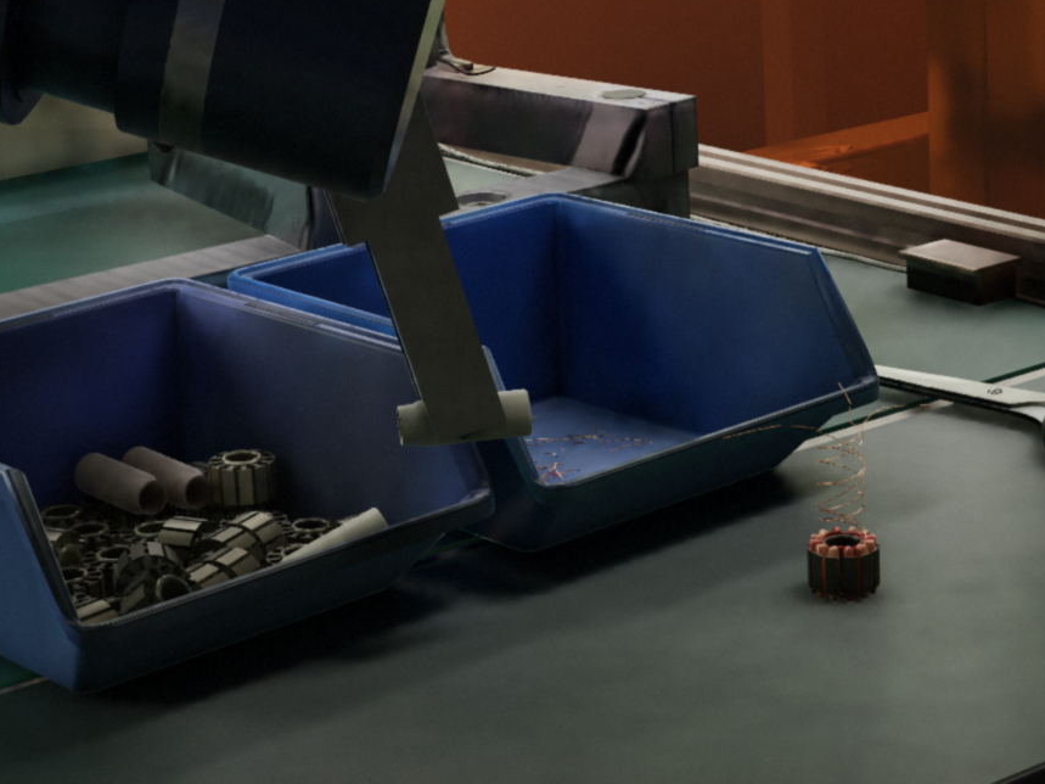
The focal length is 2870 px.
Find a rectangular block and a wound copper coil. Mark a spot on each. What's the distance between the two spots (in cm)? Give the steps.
Rectangular block: at (976, 274), depth: about 92.8 cm
Wound copper coil: at (829, 571), depth: about 69.2 cm
Gap in the image plane: about 10.7 cm
Depth gap = 92.8 - 69.2 = 23.6 cm
Straight-line distance = sqrt(gap in the image plane^2 + depth gap^2) = sqrt(10.7^2 + 23.6^2) = 25.9 cm
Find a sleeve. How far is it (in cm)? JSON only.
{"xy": [100, 470], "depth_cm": 75.0}
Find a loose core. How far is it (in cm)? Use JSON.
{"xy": [253, 480], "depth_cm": 74.4}
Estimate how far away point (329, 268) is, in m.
0.81
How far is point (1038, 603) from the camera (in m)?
0.69
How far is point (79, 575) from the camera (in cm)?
70.7
